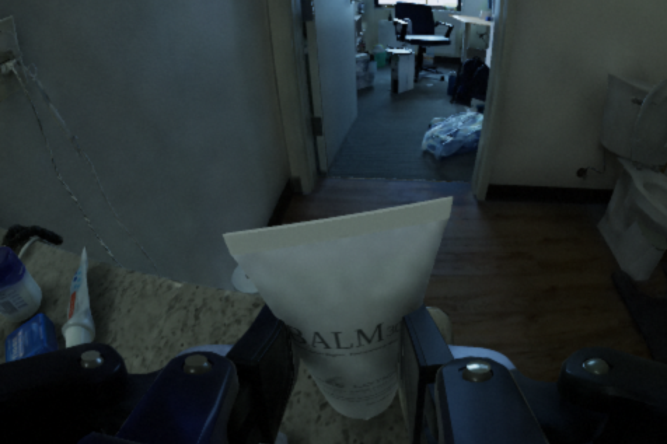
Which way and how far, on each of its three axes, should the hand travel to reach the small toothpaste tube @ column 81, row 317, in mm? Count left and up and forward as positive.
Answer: +173, -42, +51
